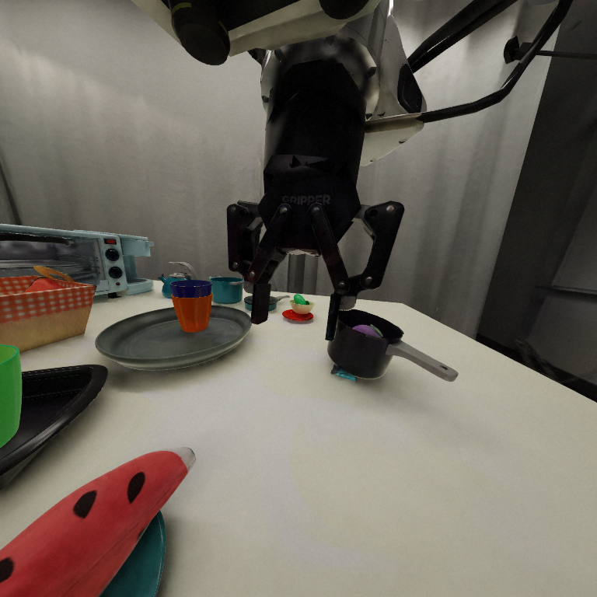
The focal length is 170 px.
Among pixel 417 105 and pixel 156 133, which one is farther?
pixel 156 133

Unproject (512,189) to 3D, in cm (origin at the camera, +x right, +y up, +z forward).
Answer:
(137.9, 70.3, 111.9)

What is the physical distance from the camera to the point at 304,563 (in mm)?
111

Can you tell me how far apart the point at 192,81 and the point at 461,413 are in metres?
1.90

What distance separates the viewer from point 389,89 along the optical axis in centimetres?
11.7

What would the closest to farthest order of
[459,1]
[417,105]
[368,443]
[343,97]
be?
[343,97], [417,105], [368,443], [459,1]

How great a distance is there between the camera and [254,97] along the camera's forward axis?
1084mm

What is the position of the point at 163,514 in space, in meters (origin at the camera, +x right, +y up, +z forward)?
(-0.098, -0.157, 0.126)

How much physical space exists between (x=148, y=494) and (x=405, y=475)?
202 millimetres

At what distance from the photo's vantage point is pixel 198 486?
0.14 metres

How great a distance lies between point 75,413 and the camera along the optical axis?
163 mm

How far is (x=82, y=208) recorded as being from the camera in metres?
1.22

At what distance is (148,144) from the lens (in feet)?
3.74

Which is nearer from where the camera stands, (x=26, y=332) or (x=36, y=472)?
(x=36, y=472)

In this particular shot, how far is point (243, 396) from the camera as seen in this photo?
9.18 inches

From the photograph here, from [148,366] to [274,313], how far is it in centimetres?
34.6

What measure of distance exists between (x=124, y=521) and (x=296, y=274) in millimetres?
1291
